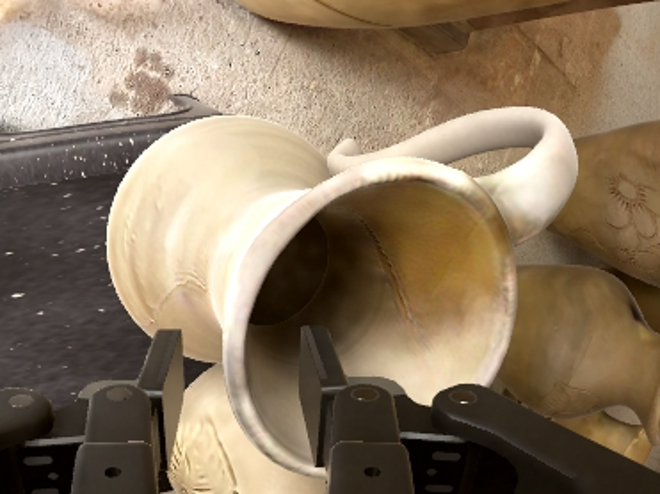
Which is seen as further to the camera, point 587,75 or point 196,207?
point 587,75

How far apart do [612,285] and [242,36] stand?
667 mm

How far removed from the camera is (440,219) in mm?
191

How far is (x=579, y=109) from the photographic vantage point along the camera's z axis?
102.5cm

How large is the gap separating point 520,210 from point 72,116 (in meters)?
0.566

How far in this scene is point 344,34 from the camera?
2.349 feet

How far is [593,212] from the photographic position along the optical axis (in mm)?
769

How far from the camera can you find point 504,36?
0.875m

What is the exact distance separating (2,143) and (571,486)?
1.313 feet

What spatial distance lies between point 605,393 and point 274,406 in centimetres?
68.1

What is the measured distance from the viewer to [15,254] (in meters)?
0.319

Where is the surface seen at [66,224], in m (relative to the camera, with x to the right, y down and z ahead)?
(-0.190, -0.014, 0.334)

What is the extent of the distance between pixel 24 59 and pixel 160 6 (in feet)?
0.634

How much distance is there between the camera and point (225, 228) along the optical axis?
22.7cm

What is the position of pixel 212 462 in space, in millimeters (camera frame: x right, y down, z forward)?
(-75, 149, 320)

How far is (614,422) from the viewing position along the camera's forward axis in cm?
87.1

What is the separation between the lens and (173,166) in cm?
26.2

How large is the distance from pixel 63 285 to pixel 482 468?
0.335 metres

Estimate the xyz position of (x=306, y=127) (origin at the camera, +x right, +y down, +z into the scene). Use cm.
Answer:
(-3.2, -17.3, 71.8)
